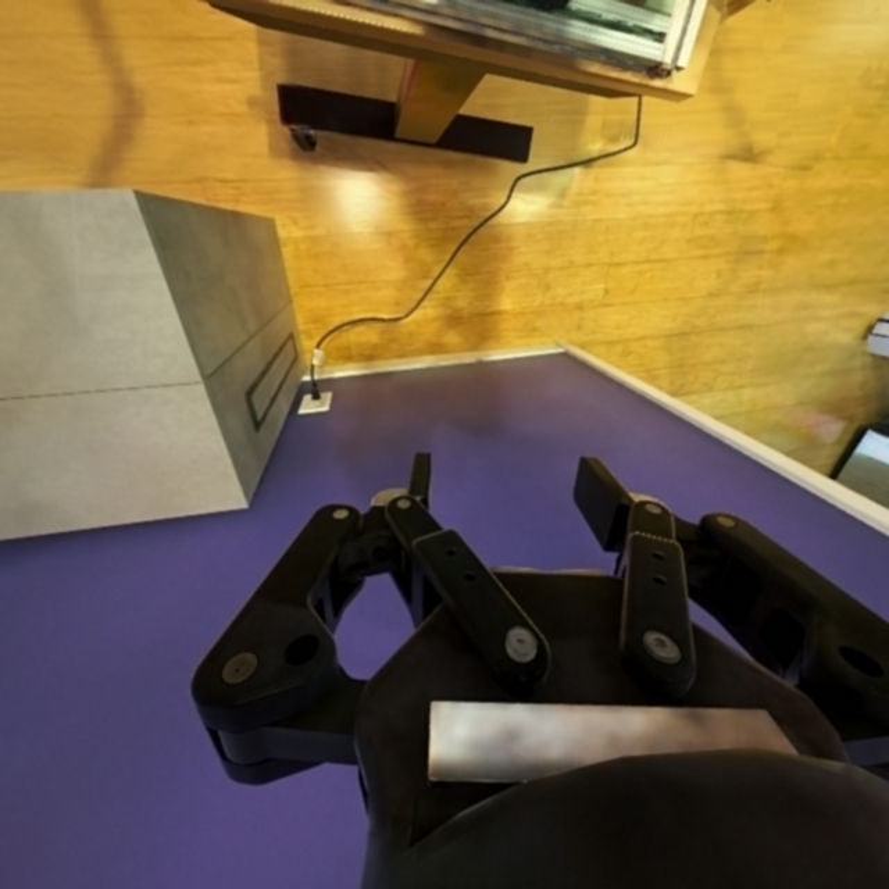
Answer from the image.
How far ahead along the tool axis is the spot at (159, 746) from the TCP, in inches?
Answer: 2 inches
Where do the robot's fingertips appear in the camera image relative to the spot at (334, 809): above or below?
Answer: above
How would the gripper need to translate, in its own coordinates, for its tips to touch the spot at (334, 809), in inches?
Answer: left: 4 inches; down: 12 inches; forward: 0 inches
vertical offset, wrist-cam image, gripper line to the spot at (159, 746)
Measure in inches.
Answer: down: 12 inches
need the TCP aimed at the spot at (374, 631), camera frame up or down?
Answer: down
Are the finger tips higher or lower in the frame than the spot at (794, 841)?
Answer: higher
